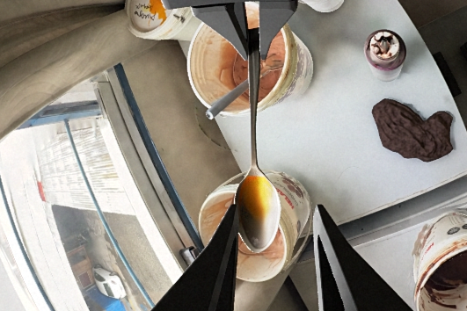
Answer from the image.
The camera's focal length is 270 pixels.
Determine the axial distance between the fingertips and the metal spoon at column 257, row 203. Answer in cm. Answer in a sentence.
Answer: The approach depth from the fingertips to the metal spoon at column 257, row 203 is about 4.7 centimetres.
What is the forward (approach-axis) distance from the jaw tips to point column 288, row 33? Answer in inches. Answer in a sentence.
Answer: To be level with point column 288, row 33, the gripper must still advance 12.9 inches.
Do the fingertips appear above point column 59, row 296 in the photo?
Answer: Yes.
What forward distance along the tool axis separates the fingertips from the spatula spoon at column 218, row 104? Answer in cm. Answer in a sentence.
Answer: The axial distance from the jaws to the spatula spoon at column 218, row 104 is 29.4 centimetres.
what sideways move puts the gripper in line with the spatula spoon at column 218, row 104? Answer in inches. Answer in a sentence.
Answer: The left-right offset of the spatula spoon at column 218, row 104 with respect to the end effector is 3.3 inches left.
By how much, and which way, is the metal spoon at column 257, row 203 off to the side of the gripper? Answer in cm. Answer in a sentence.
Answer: Measured sideways from the fingers, the position of the metal spoon at column 257, row 203 is 1.2 centimetres left.
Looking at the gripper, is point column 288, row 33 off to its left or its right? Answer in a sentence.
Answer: With the gripper as reference, point column 288, row 33 sits to the right.
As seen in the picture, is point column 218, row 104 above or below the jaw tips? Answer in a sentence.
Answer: Point column 218, row 104 appears above the jaw tips in the picture.
